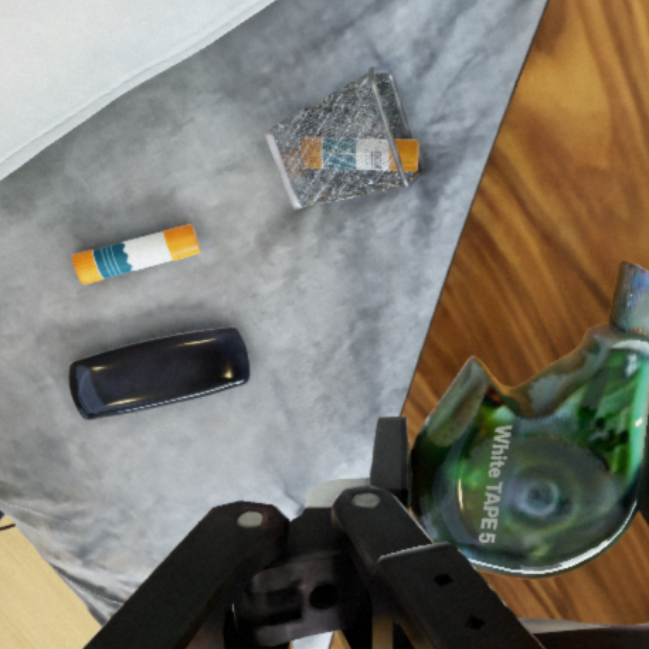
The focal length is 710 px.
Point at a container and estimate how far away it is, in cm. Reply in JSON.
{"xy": [299, 199], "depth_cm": 62.8}
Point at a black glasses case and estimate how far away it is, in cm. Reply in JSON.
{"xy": [115, 388], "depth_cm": 64.4}
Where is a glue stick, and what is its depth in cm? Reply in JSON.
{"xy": [95, 269], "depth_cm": 60.9}
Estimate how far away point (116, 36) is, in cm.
45.6
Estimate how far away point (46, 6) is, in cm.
42.7
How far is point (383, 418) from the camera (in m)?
0.160
